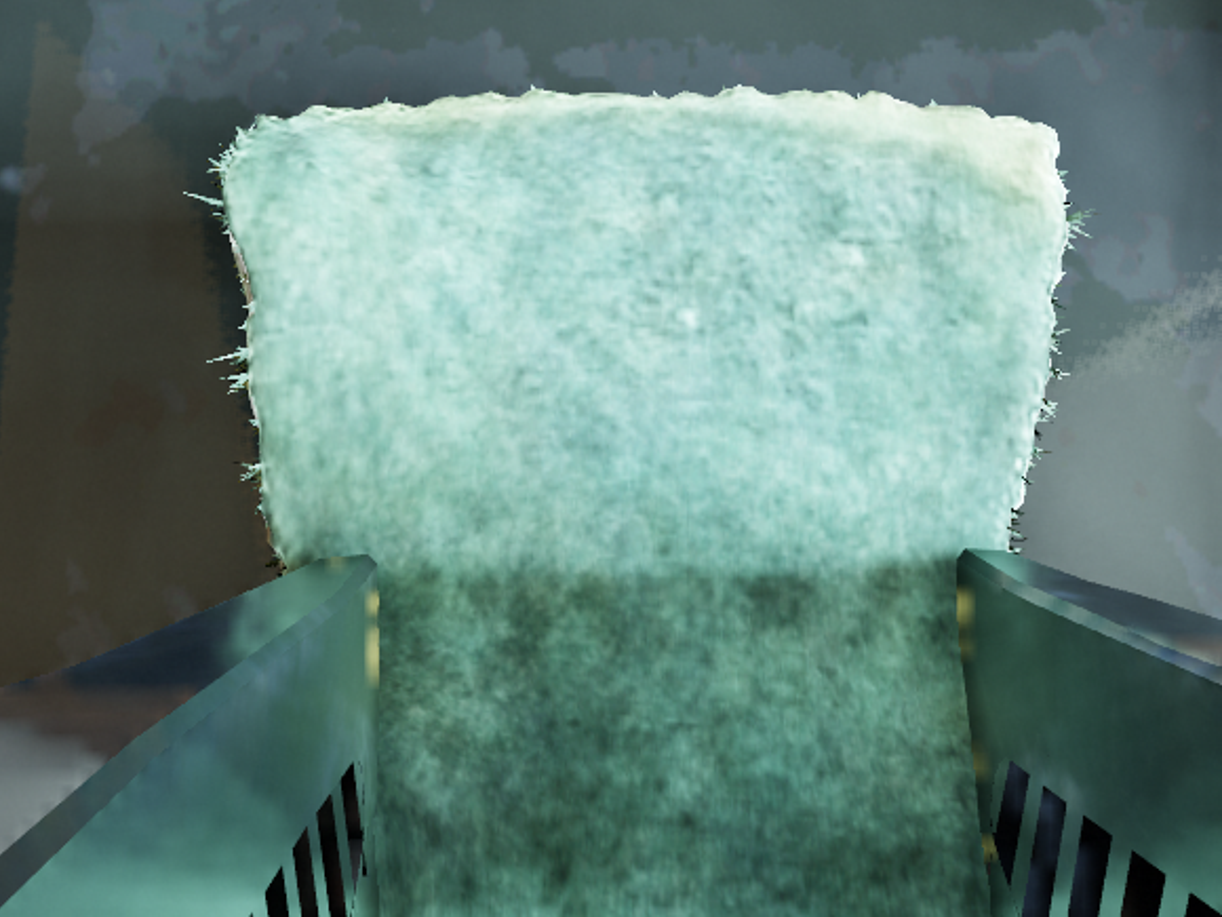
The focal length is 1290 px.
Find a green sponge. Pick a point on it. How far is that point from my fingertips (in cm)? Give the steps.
Where the fingertips would meet: pixel (663, 649), depth ≈ 8.9 cm
Green sponge: pixel (843, 346), depth ≈ 8.0 cm
Ahead = object depth − fingertip depth = 8.0 − 8.9 = -0.9 cm
Right of the fingertips ≈ 1.0 cm
Down from the fingertips ≈ -2.0 cm
Total distance = √(ahead² + right² + down²) = √((-0.9)² + 1.0² + (-2.0)²) = 2.4 cm
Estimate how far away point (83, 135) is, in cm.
13.2
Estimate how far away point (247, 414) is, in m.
0.12
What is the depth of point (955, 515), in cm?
8.3
